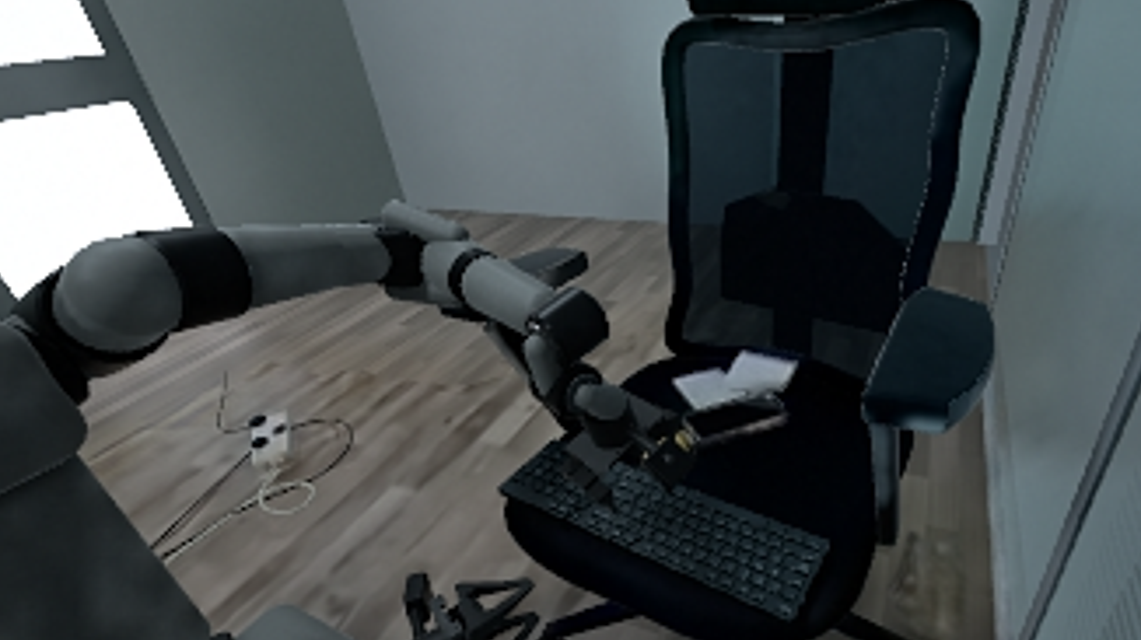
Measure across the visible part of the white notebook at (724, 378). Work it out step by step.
Real span ~ 21.4 cm
Opposite edges: (676, 389), (797, 363)
Span in the image = sqrt((797 - 676)**2 + (389 - 363)**2) = 124 px
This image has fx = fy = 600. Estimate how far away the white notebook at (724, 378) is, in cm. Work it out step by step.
Depth = focal length * real span / span in the image = 600 * 21.4 / 124 = 103.5 cm
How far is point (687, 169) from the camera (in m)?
1.02
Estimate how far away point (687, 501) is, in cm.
80.6
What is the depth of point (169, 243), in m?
0.50
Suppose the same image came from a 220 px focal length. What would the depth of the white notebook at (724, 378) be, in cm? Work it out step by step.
Depth = focal length * real span / span in the image = 220 * 21.4 / 124 = 38.0 cm
